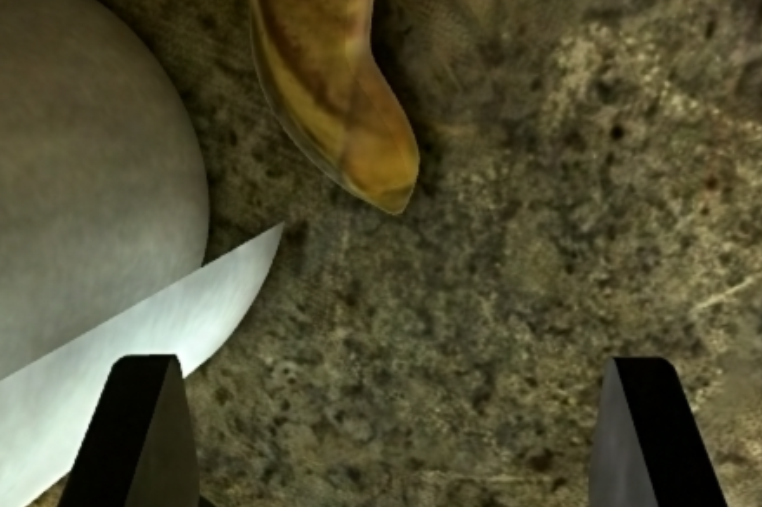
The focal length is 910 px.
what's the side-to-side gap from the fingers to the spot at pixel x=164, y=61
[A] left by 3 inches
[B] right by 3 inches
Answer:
[A]
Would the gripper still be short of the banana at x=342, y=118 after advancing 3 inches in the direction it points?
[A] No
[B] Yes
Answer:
[B]
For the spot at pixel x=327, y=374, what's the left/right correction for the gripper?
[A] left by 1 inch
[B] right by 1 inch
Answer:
[A]
